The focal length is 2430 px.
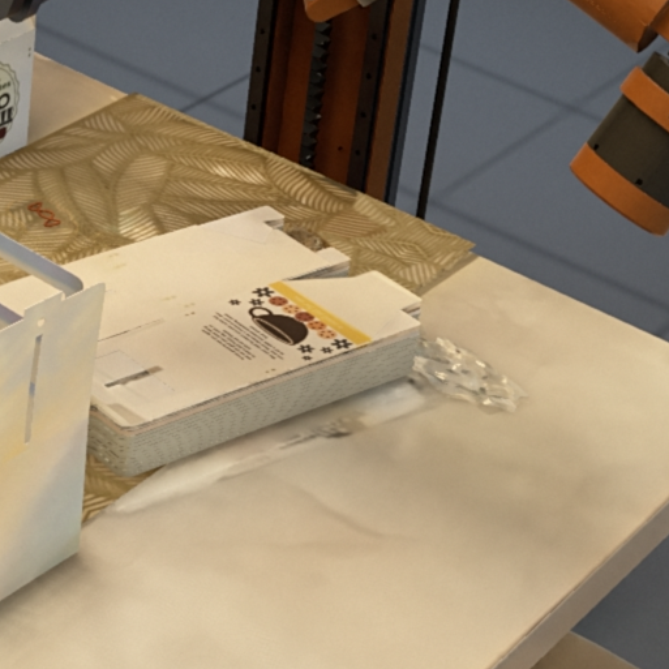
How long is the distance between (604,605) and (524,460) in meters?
1.053

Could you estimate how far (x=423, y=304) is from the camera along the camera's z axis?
1803mm

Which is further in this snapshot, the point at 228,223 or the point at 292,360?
the point at 228,223

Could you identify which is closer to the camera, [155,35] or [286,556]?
[286,556]

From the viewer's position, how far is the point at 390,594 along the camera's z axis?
151.6 centimetres

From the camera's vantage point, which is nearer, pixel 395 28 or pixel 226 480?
pixel 226 480

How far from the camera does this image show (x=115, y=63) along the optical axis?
11.807 feet

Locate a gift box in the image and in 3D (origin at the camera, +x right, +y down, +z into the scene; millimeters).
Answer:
(11, 460), at (-187, 73, 1410)

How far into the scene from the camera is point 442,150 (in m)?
3.496

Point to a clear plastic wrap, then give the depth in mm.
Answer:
(466,365), 1718 mm

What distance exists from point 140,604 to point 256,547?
0.313 ft

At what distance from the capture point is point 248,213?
1823 millimetres

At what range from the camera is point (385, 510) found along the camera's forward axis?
158.7cm

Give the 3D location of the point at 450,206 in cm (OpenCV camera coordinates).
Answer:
(16.1, -17.7, 336.3)

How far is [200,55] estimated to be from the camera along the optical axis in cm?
365.3

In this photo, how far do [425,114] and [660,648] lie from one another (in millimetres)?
1191

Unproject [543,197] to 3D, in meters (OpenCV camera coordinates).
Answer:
(0.294, -0.193, 3.416)

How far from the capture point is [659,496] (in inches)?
64.41

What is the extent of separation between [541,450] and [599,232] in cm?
171.7

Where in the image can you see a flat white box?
(235, 291)
